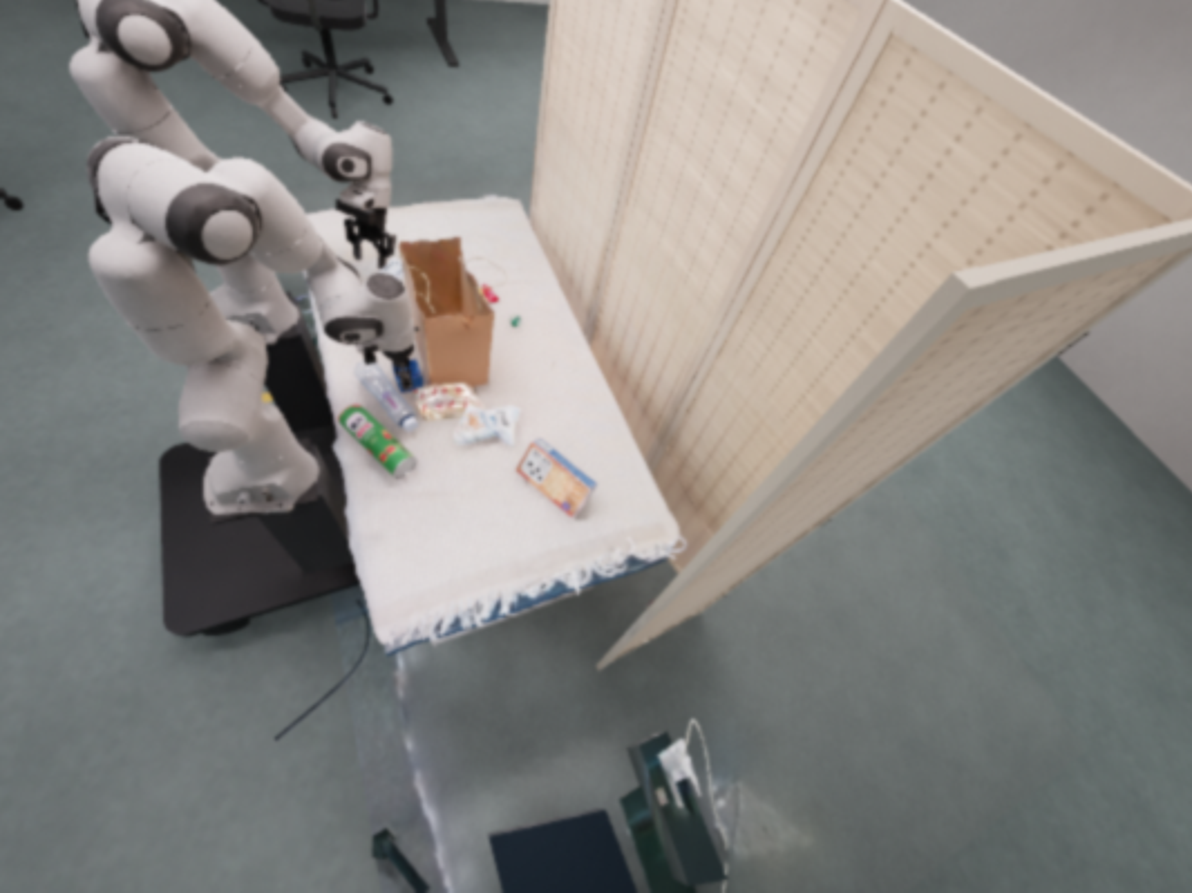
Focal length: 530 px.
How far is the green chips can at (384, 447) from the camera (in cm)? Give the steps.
True span: about 21.0 cm
Edges: (346, 409), (409, 472)
Span in the image = sqrt((409 - 346)^2 + (472 - 409)^2) = 89 px
Depth = focal length * true span / span in the image = 530 * 21.0 / 89 = 125.1 cm
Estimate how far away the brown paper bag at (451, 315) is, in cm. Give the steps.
True span: about 36.7 cm
Edges: (438, 239), (464, 382)
Span in the image = sqrt((464 - 438)^2 + (382 - 239)^2) = 145 px
Depth = focal length * true span / span in the image = 530 * 36.7 / 145 = 134.1 cm
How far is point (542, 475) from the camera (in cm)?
129.8
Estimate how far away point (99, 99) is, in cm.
91.4
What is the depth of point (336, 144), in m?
1.203
